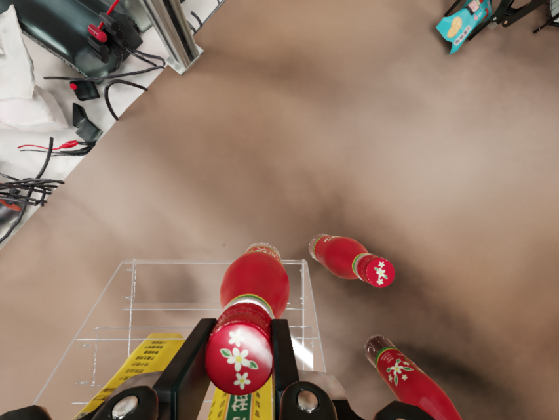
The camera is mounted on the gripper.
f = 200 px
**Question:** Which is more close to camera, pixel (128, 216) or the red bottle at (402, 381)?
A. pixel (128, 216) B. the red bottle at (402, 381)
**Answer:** B. the red bottle at (402, 381)

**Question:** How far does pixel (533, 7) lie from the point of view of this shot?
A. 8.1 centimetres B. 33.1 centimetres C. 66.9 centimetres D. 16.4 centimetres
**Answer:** B. 33.1 centimetres

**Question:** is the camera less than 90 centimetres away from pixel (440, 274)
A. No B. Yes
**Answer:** B. Yes

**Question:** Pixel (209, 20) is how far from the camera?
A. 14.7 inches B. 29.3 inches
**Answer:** A. 14.7 inches

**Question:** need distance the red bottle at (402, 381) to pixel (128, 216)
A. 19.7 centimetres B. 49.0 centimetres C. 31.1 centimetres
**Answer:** B. 49.0 centimetres

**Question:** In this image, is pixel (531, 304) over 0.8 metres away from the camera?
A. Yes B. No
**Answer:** B. No

